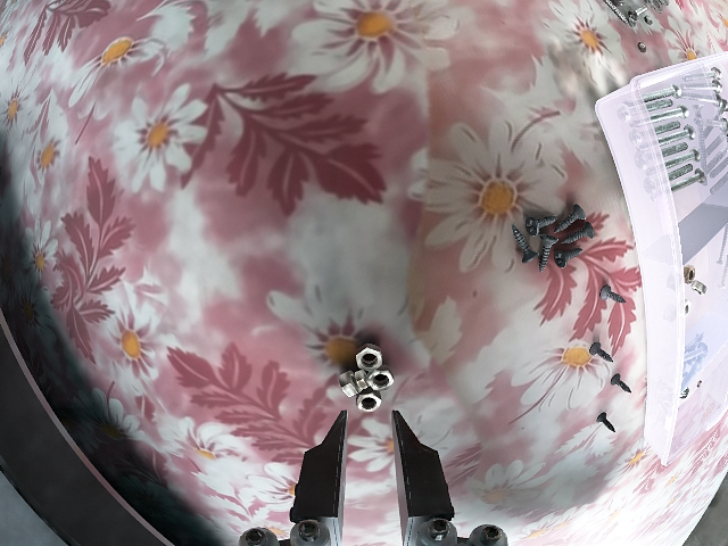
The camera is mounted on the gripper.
Operator: How far off is pixel x=454, y=491 from whoever took this picture, in centimeters? Reply in plain English.
Robot: 15.7 centimeters, roughly.
Operator: Using depth, how far is the hex nut at x=371, y=347 from pixel x=510, y=290, in centimeters? Reply in plain English.
Robot: 6.4 centimeters or so.
Operator: Taking depth into account, what's the distance between pixel x=170, y=307 and pixel x=454, y=491, in centimeters? Reply in plain English.
Robot: Just about 18.8 centimeters.
Operator: Is the gap between the camera and the hex nut at x=371, y=347 smaller than 6.8 centimeters?
Robot: No
Operator: Can you tell how far pixel x=170, y=307 is from the camera, in centimeters? Reply in plain English.
Robot: About 12.9 centimeters from the camera.
Operator: Estimate the distance between the camera and pixel x=598, y=172. Report lengths in centimeters. Reply in plain English.
Robot: Its depth is about 11.4 centimeters.
Operator: depth of pixel x=255, y=185
Report lengths in centimeters. Reply in plain English.
Robot: Estimated at 11.7 centimeters.
